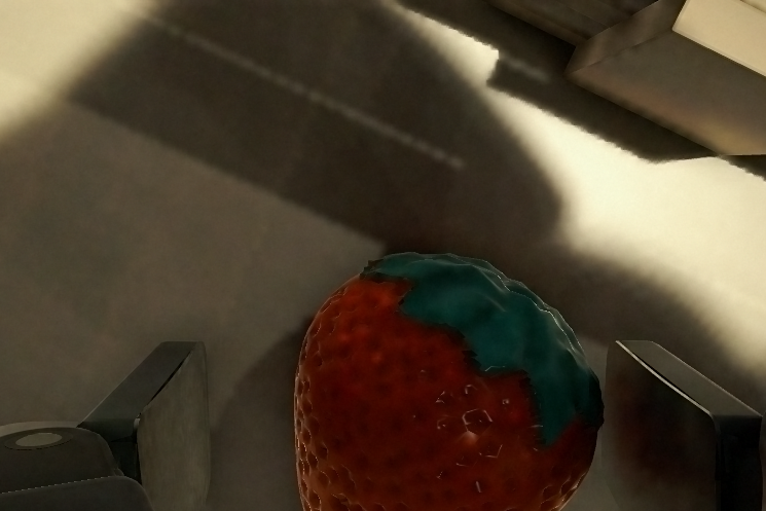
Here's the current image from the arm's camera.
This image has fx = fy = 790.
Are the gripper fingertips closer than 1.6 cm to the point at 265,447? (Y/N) N.
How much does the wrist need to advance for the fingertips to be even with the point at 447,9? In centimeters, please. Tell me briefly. Approx. 1.8 cm.
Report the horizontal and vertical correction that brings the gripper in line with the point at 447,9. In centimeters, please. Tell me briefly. About 0.7 cm right and 6.1 cm up.
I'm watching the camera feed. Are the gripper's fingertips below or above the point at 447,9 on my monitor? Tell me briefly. In the image, the gripper's fingertips are below the point at 447,9.
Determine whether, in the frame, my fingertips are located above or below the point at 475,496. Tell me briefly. In the frame, the fingertips are above the point at 475,496.
